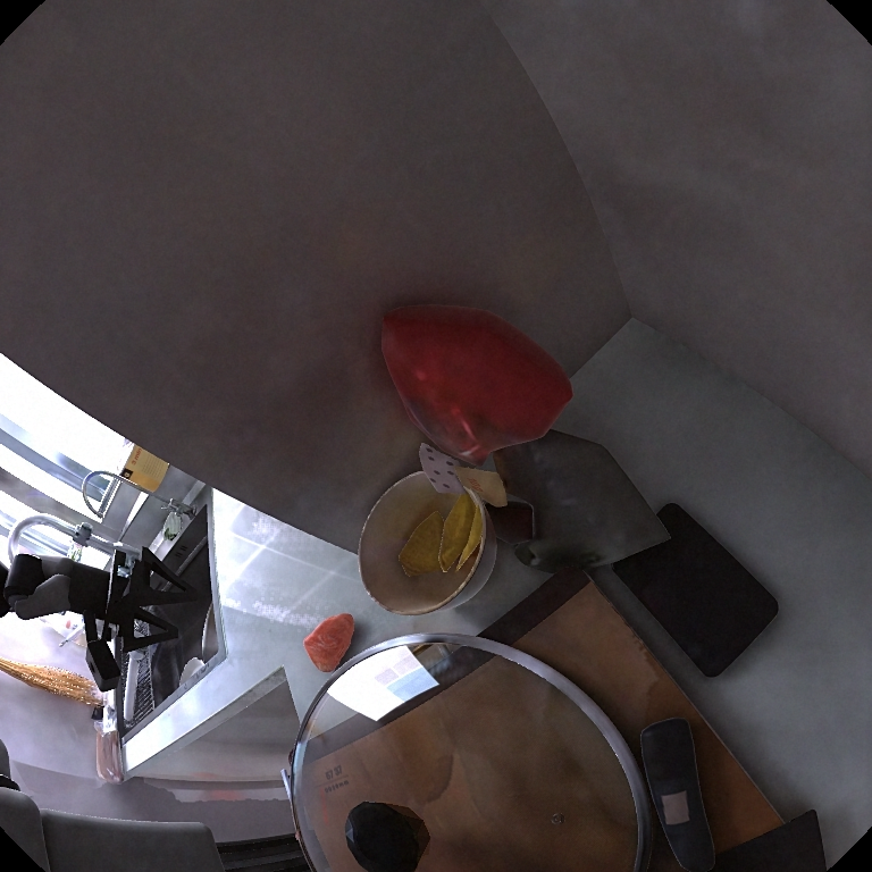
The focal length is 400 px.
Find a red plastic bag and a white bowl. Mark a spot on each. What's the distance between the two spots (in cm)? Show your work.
Red plastic bag: pixel (462, 382), depth ≈ 23.1 cm
White bowl: pixel (422, 537), depth ≈ 36.1 cm
Difference in the image plane ≈ 12.7 cm
Depth difference = 36.1 − 23.1 = 13.0 cm
Total distance = √(difference in the image plane² + depth difference²) = √(12.7² + 13.0²) = 18.2 cm
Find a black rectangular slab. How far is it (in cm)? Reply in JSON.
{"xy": [714, 625], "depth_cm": 21.6}
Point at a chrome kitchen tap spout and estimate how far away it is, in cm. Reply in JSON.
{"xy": [49, 519], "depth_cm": 60.9}
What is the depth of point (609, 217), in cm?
29.5
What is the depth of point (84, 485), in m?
0.566
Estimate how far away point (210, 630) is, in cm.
80.8
